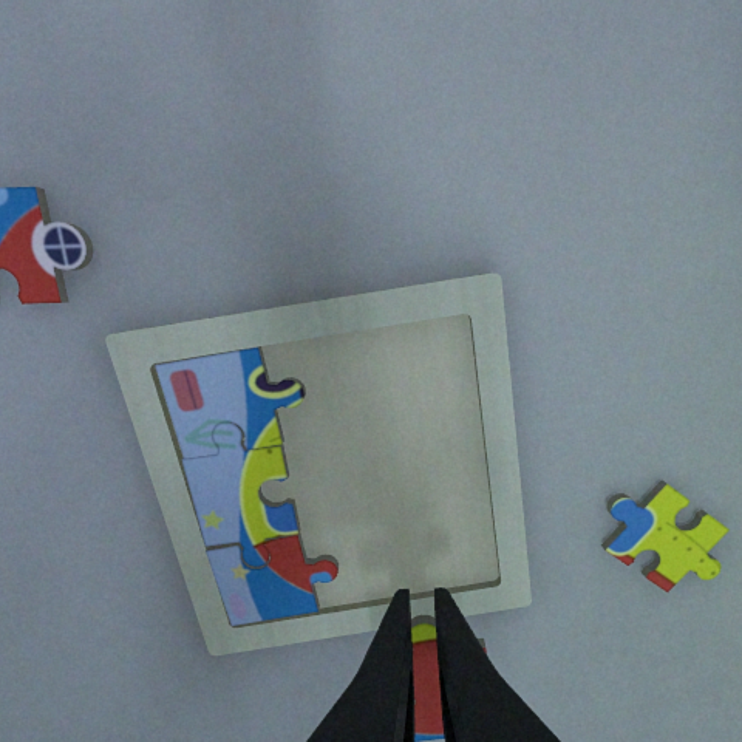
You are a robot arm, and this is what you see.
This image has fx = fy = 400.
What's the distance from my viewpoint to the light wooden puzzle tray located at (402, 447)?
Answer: ~118 millimeters
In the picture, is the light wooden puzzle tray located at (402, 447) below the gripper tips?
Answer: no
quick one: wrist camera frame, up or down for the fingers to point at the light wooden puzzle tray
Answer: up
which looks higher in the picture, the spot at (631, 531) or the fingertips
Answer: the spot at (631, 531)
